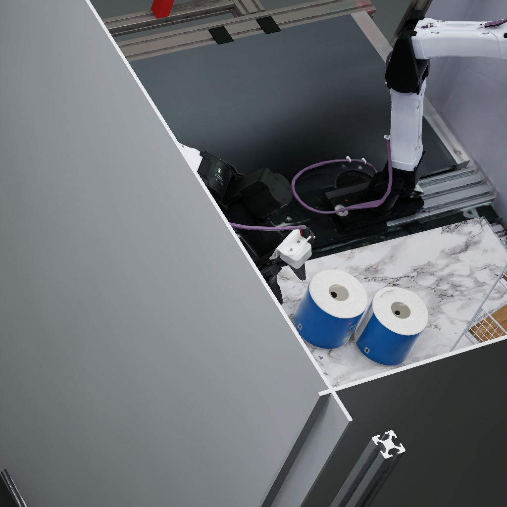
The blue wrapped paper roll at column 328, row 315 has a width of 11 cm.
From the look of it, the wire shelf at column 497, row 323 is 301 cm from the camera.
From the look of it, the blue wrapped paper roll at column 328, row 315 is 322 cm from the camera.
